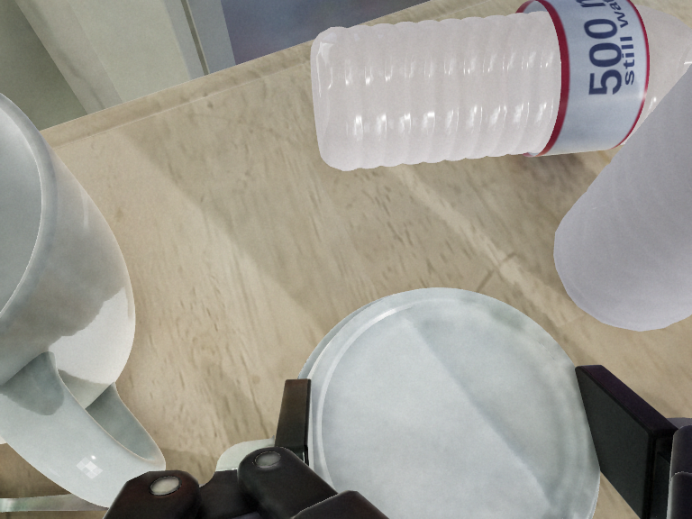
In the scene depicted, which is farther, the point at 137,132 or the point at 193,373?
the point at 137,132

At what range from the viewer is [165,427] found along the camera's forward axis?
0.227 meters

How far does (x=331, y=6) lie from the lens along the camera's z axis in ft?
4.825

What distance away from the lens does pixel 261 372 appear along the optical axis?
237 millimetres

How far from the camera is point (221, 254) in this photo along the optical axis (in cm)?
25.5

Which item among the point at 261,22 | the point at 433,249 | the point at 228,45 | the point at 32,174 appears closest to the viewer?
the point at 32,174

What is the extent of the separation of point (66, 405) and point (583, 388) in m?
0.129

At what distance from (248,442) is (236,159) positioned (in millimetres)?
171

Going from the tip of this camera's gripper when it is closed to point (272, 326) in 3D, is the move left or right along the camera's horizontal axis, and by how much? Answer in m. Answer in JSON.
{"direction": "left", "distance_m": 0.056}

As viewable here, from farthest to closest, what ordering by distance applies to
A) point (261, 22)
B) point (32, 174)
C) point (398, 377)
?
point (261, 22) → point (32, 174) → point (398, 377)

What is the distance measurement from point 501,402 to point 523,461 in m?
0.016

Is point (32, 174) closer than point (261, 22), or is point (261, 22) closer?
point (32, 174)

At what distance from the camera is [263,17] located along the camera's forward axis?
4.775 feet

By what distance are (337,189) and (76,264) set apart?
0.140 metres

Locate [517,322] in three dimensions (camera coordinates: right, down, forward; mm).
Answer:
(47, 17, 162)

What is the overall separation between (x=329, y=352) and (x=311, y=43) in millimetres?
202

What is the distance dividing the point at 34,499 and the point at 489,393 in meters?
0.163

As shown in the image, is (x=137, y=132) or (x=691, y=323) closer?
(x=691, y=323)

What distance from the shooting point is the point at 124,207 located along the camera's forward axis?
0.861ft

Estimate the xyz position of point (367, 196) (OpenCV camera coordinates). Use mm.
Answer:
(10, -29, 268)

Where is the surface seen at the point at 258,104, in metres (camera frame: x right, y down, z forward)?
(-0.043, -0.075, 0.285)

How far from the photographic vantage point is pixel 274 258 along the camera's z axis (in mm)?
255

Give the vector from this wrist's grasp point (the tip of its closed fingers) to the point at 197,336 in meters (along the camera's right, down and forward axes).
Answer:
(-0.087, -0.004, 0.075)

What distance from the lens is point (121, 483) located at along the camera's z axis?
152 mm

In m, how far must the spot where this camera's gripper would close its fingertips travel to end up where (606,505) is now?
0.107

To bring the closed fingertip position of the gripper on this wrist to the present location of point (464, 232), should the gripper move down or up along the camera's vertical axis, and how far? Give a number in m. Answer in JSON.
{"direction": "up", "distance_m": 0.048}

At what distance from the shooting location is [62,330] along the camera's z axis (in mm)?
150
